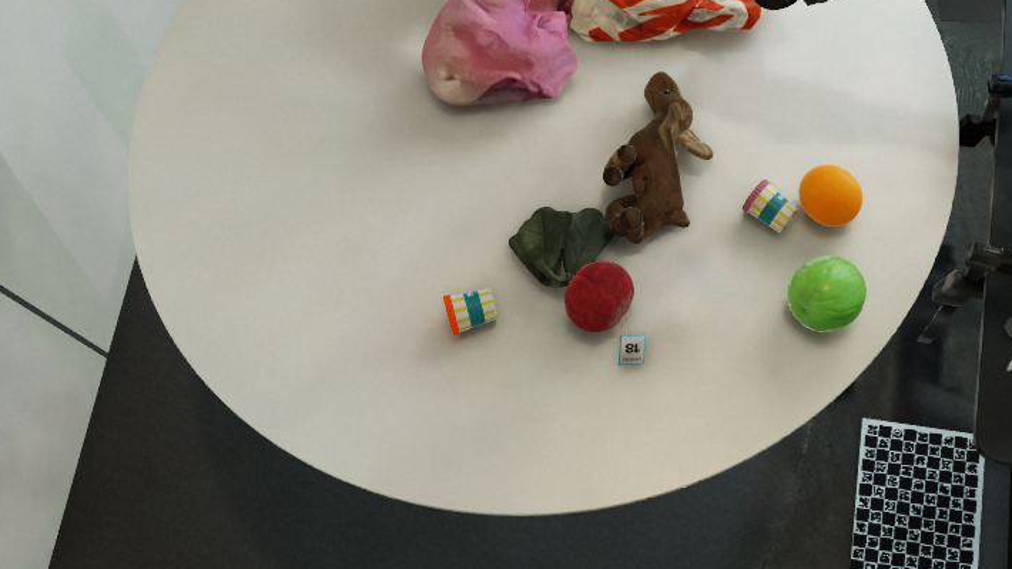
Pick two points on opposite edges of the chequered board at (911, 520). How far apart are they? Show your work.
Real span ≈ 21.5 cm
Opposite edges: (853, 516), (980, 526)
Apparent span = √((980 - 853)² + (526 - 516)²) = 127 px
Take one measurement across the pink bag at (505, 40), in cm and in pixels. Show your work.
Real span ≈ 17.9 cm
Opposite edges: (423, 44), (568, 38)
Apparent span = √((568 - 423)² + (44 - 38)²) = 145 px
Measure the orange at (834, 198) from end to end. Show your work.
Real span ≈ 7.2 cm
Opposite edges: (806, 171), (853, 217)
Apparent span = √((853 - 806)² + (217 - 171)²) = 66 px
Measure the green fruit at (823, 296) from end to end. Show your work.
Real span ≈ 8.2 cm
Opposite edges: (799, 320), (855, 265)
Apparent span = √((855 - 799)² + (320 - 265)²) = 78 px
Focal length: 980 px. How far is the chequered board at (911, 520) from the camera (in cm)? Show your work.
Distance from the camera = focal length × real span / apparent span = 980 × 21.5 / 127 = 165.9 cm
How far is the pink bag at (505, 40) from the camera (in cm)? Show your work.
Distance from the camera = focal length × real span / apparent span = 980 × 17.9 / 145 = 121.0 cm
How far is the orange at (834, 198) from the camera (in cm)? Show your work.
Distance from the camera = focal length × real span / apparent span = 980 × 7.2 / 66 = 106.9 cm
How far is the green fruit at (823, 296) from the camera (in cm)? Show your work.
Distance from the camera = focal length × real span / apparent span = 980 × 8.2 / 78 = 103.0 cm
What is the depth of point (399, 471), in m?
0.987
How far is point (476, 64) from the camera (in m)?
1.129
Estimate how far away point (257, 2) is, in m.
1.286
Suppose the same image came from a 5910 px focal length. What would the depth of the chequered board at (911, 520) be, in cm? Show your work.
Distance from the camera = focal length × real span / apparent span = 5910 × 21.5 / 127 = 1000.5 cm
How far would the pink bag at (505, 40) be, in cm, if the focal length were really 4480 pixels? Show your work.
Distance from the camera = focal length × real span / apparent span = 4480 × 17.9 / 145 = 553.0 cm
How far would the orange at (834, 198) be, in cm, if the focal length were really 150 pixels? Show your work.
Distance from the camera = focal length × real span / apparent span = 150 × 7.2 / 66 = 16.4 cm
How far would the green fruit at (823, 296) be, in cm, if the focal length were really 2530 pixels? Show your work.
Distance from the camera = focal length × real span / apparent span = 2530 × 8.2 / 78 = 266.0 cm
